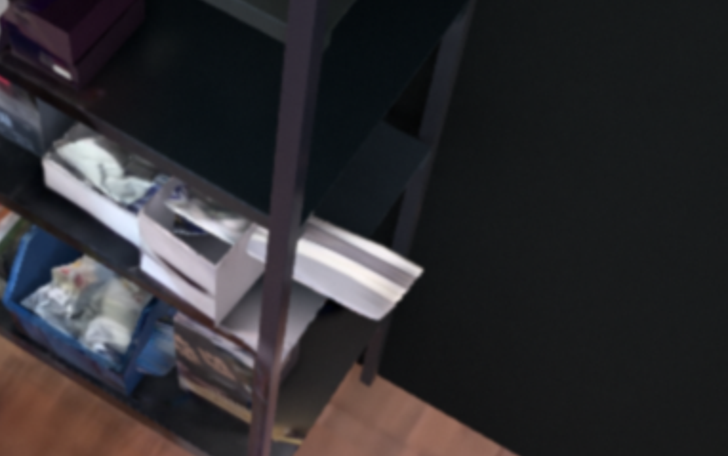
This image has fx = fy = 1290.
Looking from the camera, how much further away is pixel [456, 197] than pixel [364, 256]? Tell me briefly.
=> Subtracting the depth of pixel [364, 256] from that of pixel [456, 197] gives 0.31m.
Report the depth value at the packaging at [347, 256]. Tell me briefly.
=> From where the picture was taken, the packaging at [347, 256] is about 1.62m away.
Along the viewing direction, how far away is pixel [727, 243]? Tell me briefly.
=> Along the camera's viewing axis, pixel [727, 243] is 1.71m out.
